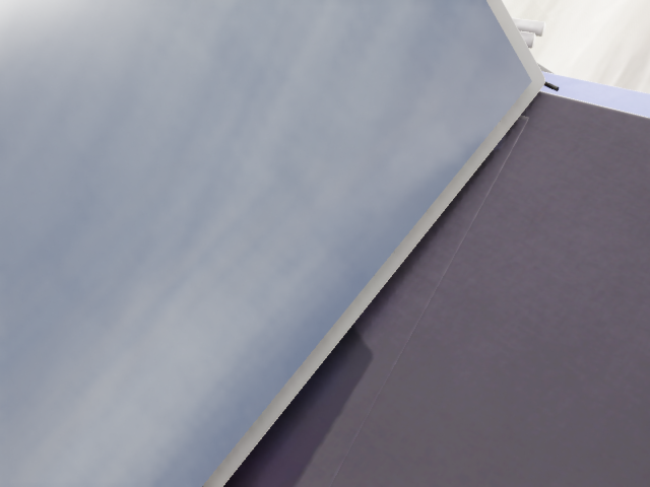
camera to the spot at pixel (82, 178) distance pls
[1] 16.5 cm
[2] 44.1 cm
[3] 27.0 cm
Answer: [2] 44.1 cm
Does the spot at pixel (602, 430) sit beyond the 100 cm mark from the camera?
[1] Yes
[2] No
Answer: [2] No
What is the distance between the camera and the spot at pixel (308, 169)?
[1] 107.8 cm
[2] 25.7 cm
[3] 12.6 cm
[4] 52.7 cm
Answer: [4] 52.7 cm
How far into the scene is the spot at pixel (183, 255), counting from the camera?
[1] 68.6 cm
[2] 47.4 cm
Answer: [2] 47.4 cm
